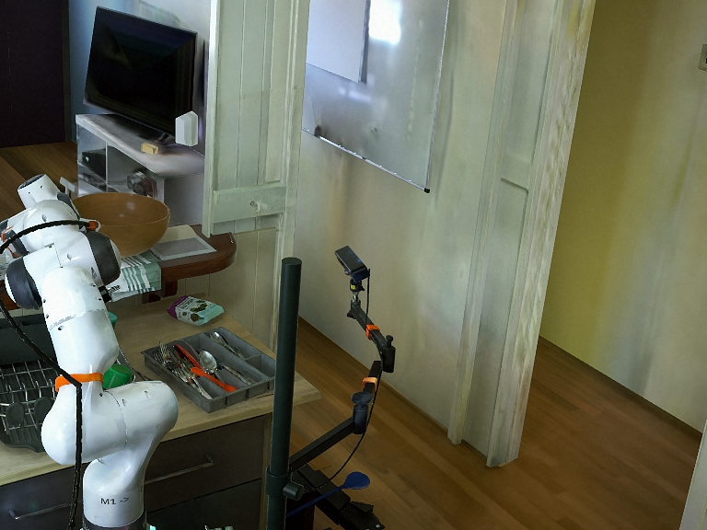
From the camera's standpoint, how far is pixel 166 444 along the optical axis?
246.4 cm

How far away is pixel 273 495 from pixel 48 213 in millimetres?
709

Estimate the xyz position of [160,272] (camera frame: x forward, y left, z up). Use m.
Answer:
(2.849, 0.530, -0.022)

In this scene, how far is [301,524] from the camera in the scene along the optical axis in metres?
3.381

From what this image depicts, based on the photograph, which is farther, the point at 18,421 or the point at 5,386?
the point at 5,386

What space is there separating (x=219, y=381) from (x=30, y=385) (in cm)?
45.0

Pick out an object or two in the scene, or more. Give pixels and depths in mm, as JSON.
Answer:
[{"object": "snack packet", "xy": [198, 306], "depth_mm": 2919}]

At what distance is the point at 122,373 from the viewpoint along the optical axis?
7.757 ft

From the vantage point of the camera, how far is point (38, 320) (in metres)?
2.562

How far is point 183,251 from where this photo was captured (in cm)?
298.7

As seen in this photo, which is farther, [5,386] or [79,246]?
[5,386]

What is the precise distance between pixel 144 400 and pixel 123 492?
17.5 cm

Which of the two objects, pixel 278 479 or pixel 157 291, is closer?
pixel 278 479

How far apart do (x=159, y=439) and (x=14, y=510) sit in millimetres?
598

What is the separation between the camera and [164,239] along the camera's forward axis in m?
3.041

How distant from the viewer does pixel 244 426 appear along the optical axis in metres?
2.582

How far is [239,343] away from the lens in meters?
2.761

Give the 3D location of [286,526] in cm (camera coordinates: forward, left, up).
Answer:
(347.4, 22.4, -87.8)
